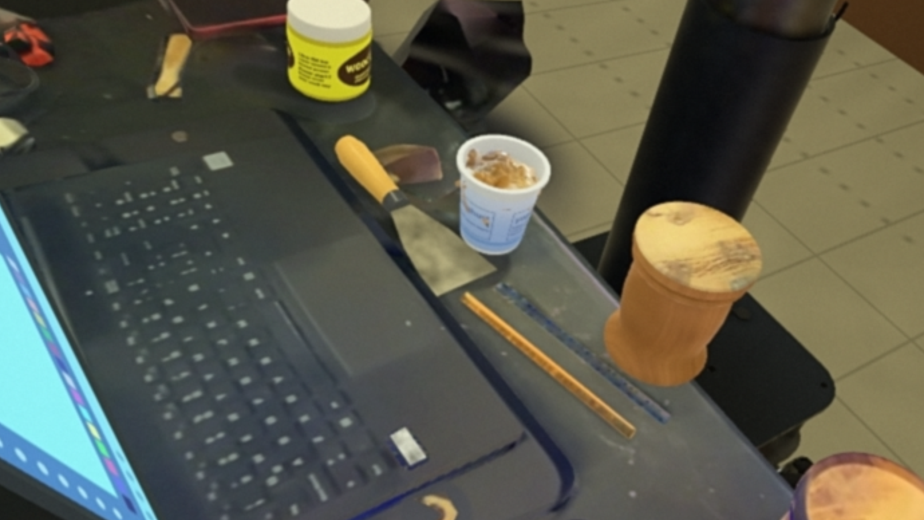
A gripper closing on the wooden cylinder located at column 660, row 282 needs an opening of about 7.7cm.
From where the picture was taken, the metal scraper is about 66.9cm away.
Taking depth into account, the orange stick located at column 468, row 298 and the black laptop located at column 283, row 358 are 15.4cm apart.
